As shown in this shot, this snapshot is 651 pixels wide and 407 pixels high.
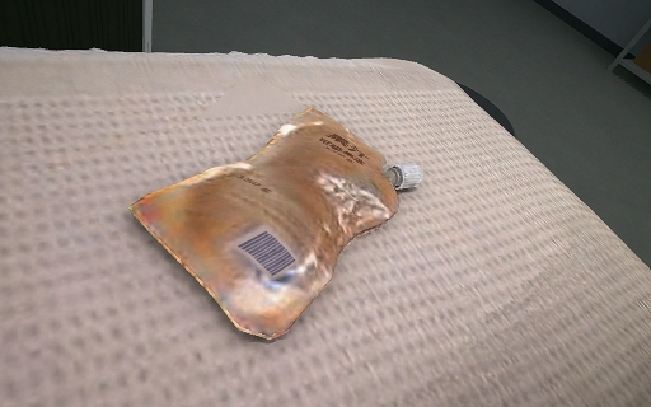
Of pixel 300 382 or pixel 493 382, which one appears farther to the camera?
pixel 493 382

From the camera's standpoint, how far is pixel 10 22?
85.8cm

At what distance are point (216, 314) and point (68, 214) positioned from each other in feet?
0.327

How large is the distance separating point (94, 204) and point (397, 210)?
0.194 meters

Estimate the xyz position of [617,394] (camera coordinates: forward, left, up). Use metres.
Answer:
(0.264, -0.180, -0.118)

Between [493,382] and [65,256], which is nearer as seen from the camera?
[65,256]

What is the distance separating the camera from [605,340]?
0.959 ft

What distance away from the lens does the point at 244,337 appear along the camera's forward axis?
0.711 ft

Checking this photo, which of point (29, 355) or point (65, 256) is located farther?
point (65, 256)

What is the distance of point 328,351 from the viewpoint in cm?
22.5

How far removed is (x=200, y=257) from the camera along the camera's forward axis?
22.4 centimetres

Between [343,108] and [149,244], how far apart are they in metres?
0.220

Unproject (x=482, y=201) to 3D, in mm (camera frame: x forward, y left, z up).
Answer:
(357, -131, 2)

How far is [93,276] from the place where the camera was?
21.4 cm

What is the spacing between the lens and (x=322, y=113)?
36.3cm

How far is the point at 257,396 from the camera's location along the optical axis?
200mm

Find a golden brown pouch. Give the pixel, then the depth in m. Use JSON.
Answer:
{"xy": [248, 215], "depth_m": 0.239}
